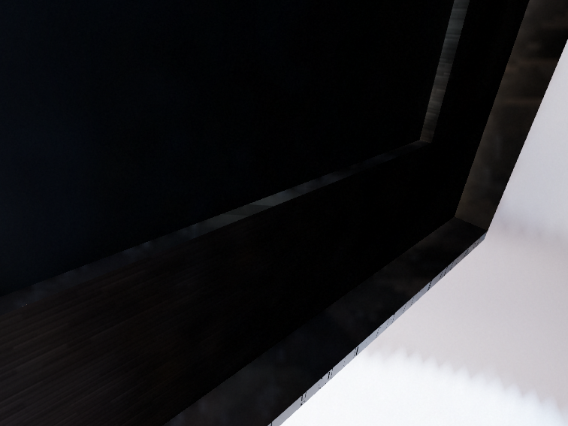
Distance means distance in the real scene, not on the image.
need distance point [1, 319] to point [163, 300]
about 445 mm

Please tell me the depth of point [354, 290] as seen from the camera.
about 2229 mm

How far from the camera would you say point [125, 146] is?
about 955 mm

